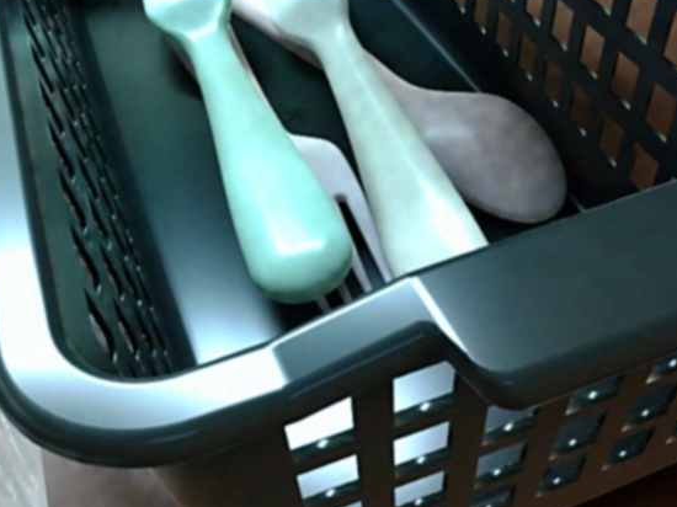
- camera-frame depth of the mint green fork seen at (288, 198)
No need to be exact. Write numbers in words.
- Eighteen centimetres
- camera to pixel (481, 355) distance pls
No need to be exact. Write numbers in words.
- Seven centimetres
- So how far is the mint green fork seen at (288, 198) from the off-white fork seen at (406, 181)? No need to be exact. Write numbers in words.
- Three centimetres
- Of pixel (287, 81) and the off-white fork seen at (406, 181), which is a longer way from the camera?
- Pixel (287, 81)
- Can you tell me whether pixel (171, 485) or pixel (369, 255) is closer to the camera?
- Pixel (171, 485)
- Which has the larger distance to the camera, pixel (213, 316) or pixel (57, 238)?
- Pixel (213, 316)
